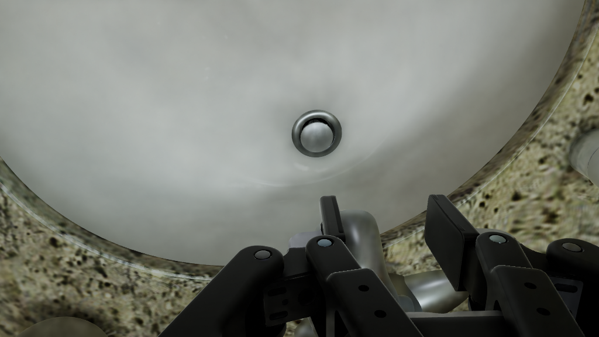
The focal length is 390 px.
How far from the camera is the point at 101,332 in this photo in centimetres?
32.3

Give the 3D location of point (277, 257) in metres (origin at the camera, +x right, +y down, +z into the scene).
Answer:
(-0.006, 0.025, 0.112)

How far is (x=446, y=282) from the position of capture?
32.3 cm

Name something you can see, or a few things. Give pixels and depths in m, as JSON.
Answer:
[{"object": "sink drain stopper", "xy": [313, 140], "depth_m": 0.431}]

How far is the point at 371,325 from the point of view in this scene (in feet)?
0.256

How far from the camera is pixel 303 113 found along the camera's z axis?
0.427 metres

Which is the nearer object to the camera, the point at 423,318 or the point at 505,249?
the point at 423,318

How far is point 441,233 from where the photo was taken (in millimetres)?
146

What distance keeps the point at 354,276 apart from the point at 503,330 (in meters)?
0.034

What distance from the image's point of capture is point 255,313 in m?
0.113

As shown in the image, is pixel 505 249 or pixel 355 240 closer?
pixel 505 249

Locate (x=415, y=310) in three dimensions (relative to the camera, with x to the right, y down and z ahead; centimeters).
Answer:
(9.0, 11.0, 30.4)

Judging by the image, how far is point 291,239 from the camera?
0.433ft

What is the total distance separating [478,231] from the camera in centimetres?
12.9

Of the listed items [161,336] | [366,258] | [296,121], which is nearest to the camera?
[161,336]

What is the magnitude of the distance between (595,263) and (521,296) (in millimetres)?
36

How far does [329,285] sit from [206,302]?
0.030m
